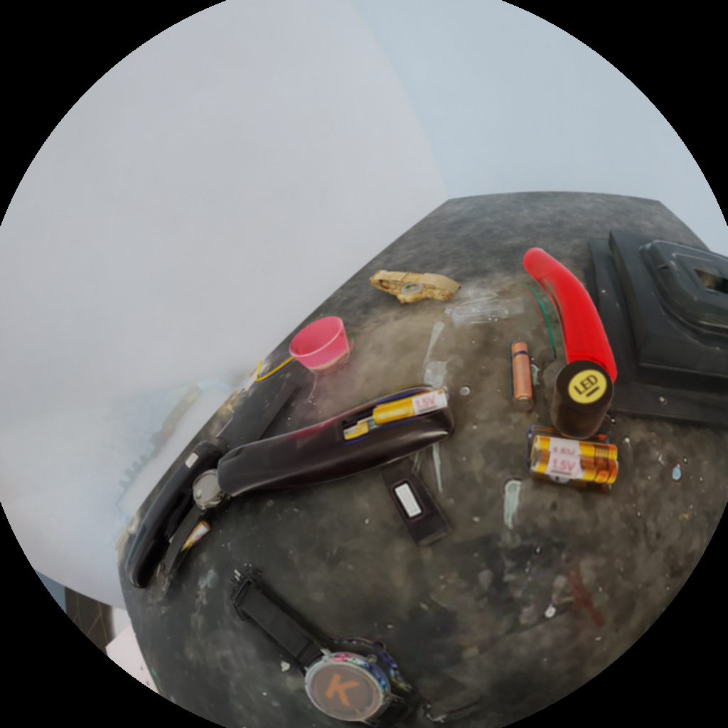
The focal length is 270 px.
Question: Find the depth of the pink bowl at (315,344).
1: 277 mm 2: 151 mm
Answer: 1

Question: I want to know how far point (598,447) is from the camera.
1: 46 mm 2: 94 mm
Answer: 2

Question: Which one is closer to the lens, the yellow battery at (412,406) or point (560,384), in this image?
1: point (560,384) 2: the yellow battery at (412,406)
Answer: 1

